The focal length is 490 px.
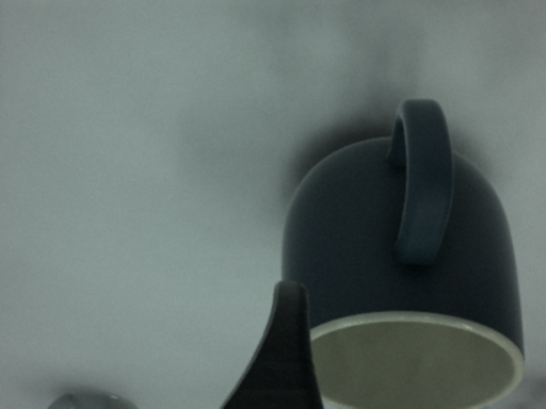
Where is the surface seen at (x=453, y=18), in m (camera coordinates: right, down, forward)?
(0.061, -0.063, 0.166)

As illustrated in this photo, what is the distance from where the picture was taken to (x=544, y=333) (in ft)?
1.00

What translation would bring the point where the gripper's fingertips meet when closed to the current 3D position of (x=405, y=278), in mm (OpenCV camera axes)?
(1, -3, 35)

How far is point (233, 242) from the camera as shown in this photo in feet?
0.89

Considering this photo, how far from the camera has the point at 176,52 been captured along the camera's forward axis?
187 millimetres

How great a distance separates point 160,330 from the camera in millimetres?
356

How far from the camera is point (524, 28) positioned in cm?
16.6

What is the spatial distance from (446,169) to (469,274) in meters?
0.04

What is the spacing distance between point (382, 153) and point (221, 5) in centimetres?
7.8

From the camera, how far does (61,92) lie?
0.21m

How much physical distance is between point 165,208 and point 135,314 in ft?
0.40

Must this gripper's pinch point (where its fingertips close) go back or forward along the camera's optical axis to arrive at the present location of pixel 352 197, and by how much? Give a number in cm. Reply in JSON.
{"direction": "forward", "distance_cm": 5.9}

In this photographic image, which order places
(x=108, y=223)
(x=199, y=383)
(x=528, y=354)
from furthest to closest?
(x=199, y=383) → (x=528, y=354) → (x=108, y=223)

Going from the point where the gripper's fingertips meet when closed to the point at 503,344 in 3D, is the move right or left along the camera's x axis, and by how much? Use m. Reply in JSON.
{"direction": "right", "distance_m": 0.030}

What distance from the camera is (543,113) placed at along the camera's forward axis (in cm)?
19.0

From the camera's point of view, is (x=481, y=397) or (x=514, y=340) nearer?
(x=514, y=340)

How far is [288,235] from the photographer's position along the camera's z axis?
7.70 inches

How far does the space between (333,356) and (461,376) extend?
0.05 meters

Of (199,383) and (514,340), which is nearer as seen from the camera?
(514,340)

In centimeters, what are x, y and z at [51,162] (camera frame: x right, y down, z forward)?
(-10.7, -2.0, 23.9)

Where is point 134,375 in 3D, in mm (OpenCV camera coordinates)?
(-118, 146, 422)

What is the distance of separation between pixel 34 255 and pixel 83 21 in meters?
0.17

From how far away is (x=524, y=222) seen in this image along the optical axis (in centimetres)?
23.4

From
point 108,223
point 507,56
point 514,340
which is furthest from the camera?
point 108,223

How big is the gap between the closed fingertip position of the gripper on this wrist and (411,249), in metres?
0.03

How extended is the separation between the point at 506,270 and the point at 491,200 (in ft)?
0.09

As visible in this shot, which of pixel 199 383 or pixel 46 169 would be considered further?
pixel 199 383
